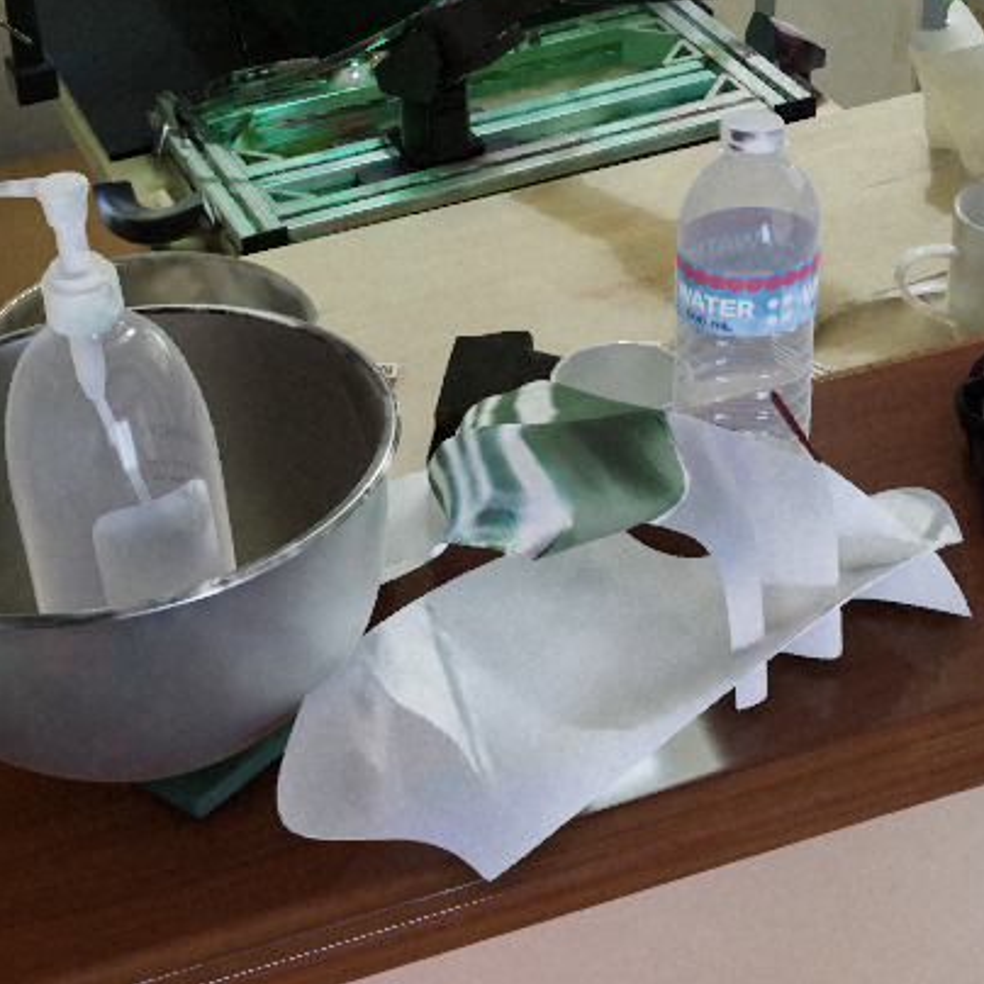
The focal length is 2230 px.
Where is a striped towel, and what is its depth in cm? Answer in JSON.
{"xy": [439, 719], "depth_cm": 93.4}
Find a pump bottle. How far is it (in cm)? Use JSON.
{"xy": [157, 476], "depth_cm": 89.7}
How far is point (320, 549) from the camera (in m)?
0.89
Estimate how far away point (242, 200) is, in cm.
182.3
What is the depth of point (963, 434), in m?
1.14
